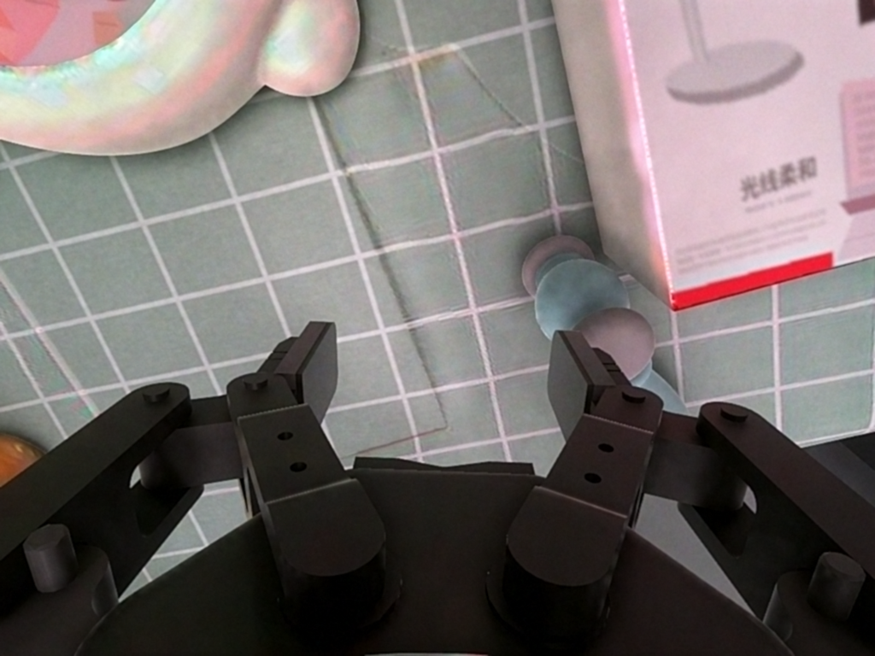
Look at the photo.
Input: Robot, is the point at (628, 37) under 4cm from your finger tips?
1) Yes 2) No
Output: 2
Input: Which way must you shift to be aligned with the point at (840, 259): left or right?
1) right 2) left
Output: 1
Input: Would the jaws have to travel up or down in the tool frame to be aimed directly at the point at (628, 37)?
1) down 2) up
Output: 2
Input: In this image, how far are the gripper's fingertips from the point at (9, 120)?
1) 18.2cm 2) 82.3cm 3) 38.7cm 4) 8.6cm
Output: 1
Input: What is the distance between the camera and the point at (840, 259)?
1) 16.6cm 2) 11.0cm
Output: 1
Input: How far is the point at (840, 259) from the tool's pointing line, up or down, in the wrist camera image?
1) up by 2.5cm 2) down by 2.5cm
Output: 1
